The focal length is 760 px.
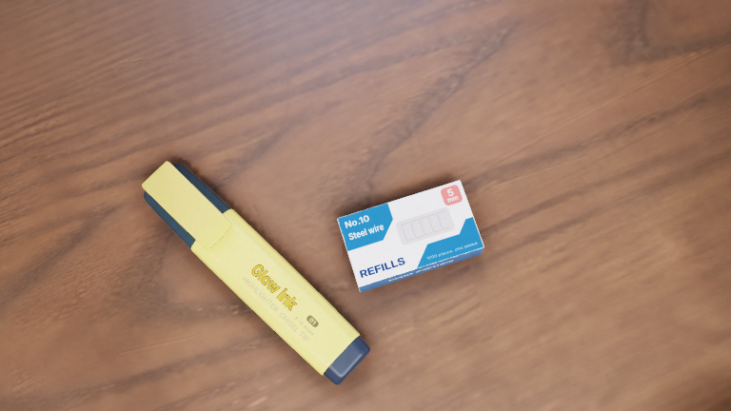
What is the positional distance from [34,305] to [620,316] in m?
0.243

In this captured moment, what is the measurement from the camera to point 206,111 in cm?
34.2

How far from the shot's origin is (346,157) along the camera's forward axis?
333 mm

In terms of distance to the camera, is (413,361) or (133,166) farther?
(133,166)

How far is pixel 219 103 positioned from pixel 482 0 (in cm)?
12.9

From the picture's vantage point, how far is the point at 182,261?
0.324 metres

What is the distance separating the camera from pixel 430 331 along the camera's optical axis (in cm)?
31.2

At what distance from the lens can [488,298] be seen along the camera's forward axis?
1.032 ft

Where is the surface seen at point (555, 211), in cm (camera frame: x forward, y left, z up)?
(32.3, -8.0, -0.3)

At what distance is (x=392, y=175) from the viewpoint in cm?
33.0

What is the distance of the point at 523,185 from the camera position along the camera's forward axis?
32.6 centimetres

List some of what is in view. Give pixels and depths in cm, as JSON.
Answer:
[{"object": "yellow highlighter", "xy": [323, 351], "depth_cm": 29.8}]

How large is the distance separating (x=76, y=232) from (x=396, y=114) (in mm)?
148

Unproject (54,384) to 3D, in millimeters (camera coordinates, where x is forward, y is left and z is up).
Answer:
(313, 127, -73)

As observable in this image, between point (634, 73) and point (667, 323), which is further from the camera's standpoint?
point (634, 73)

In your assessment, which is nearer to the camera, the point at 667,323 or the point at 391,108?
the point at 667,323

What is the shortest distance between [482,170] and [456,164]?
0.011 meters

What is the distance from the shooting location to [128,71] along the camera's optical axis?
1.144 ft
